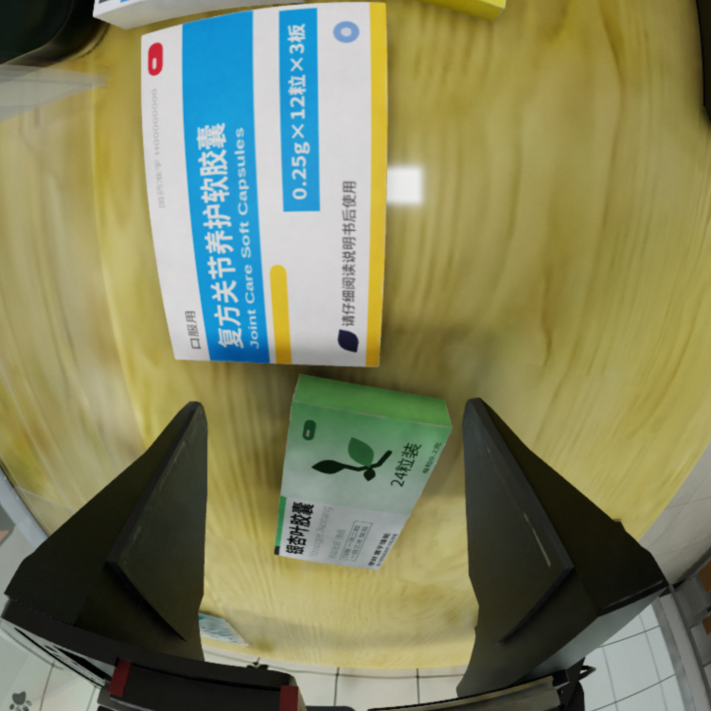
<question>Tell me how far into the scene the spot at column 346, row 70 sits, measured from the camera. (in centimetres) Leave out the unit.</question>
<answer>8.7</answer>
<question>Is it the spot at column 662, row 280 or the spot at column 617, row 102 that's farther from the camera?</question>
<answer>spot at column 662, row 280</answer>
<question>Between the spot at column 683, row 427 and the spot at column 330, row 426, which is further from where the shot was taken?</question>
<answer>spot at column 683, row 427</answer>
